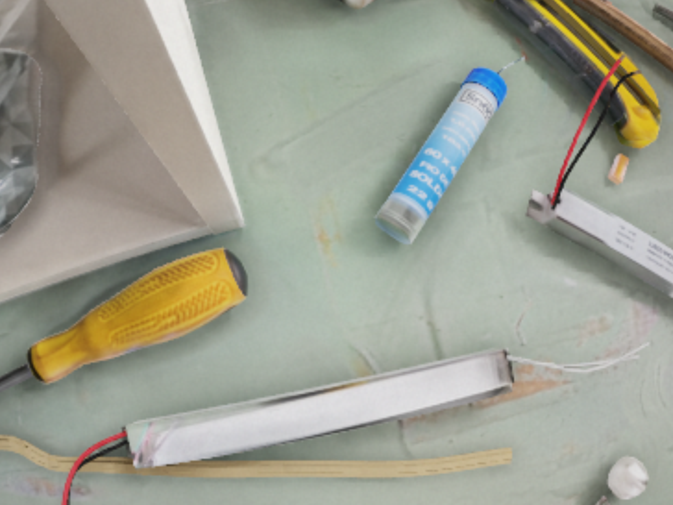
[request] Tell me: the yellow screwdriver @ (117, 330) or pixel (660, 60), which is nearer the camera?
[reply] The yellow screwdriver @ (117, 330)
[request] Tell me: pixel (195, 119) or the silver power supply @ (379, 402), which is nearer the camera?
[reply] Pixel (195, 119)
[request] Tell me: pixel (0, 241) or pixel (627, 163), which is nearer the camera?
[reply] Pixel (0, 241)
